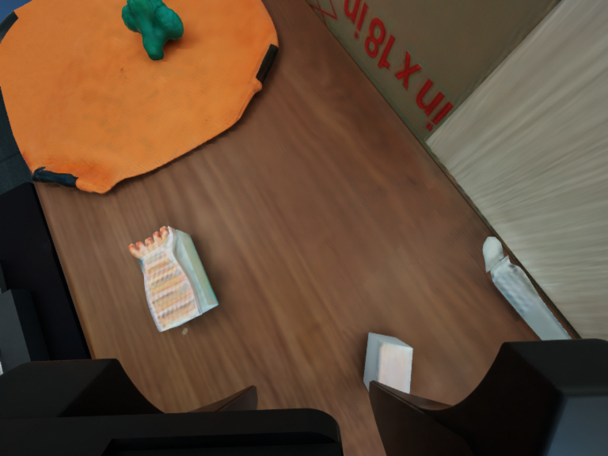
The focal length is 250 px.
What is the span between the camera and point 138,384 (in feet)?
0.638

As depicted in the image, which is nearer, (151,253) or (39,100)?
(151,253)

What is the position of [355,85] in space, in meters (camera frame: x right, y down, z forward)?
(0.052, -0.144, 0.250)

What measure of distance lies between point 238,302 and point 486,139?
0.226 metres

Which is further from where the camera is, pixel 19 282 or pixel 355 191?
pixel 19 282

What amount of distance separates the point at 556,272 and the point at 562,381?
20.8 centimetres

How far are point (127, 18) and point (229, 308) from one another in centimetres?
29.5

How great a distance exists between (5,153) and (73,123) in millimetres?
1505

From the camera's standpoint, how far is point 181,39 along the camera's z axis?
26.9 centimetres

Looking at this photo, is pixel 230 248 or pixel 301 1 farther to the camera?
pixel 301 1

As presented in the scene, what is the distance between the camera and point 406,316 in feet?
0.650

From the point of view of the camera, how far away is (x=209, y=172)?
0.768ft

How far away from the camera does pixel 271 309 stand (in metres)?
0.203

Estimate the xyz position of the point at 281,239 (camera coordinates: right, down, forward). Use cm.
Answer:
(-2.0, 1.0, 21.7)

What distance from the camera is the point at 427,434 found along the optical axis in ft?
0.241

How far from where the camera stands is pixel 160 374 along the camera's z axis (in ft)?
0.641

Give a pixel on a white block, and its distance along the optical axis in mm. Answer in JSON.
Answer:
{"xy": [177, 290], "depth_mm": 181}

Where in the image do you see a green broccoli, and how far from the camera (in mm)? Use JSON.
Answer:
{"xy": [145, 17], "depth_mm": 237}

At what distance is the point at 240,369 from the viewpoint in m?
0.194
